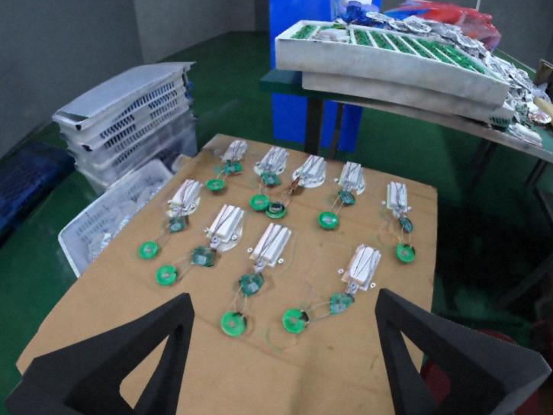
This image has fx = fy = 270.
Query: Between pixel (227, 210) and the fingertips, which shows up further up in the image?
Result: In the image, pixel (227, 210) appears further up.
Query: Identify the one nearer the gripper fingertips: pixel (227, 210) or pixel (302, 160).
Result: Pixel (227, 210) is nearest.
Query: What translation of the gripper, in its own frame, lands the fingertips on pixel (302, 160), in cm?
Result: You'd move 2.9 cm right, 2.3 cm down and 39.3 cm forward.
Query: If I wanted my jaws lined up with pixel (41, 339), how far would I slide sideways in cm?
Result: Best guess: 33.5 cm left.
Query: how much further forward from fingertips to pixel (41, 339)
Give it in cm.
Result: About 4.6 cm along the axis.
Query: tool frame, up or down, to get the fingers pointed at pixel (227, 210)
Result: Move the gripper down.
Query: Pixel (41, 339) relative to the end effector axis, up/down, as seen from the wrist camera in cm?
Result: 16.7 cm down.
